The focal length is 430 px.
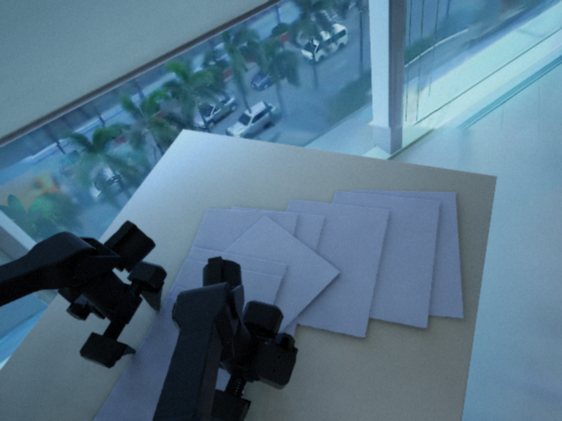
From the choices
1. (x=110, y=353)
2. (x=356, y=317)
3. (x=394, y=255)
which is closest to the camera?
(x=110, y=353)

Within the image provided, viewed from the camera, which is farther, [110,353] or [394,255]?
[394,255]

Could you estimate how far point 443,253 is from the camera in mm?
789

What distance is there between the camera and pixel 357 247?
32.59 inches

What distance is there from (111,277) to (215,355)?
29.5cm

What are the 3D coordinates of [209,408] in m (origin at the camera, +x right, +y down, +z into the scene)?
(-0.065, 0.180, 0.387)

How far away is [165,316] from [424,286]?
1.571ft

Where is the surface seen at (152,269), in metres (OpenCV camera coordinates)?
(-0.231, 0.107, 0.767)

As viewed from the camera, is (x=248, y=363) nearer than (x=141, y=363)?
Yes

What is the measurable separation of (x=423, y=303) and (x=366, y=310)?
0.321 feet

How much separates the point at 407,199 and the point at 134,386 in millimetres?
623

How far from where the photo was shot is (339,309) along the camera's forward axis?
756 millimetres

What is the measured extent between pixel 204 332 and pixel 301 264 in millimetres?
395

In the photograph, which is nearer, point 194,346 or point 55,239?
point 194,346

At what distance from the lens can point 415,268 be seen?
77.7cm

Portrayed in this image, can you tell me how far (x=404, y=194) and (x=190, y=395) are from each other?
65.2cm

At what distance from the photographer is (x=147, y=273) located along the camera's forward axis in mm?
763

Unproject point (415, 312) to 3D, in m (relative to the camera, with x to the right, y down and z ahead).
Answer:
(0.229, 0.174, 0.726)

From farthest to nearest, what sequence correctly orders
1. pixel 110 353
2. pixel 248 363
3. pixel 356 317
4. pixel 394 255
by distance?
pixel 394 255 → pixel 356 317 → pixel 110 353 → pixel 248 363

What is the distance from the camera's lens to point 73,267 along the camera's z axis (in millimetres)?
583

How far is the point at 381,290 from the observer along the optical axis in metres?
0.764

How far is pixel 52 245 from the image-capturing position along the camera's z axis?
0.593 m

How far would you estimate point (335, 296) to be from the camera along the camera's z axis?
773mm
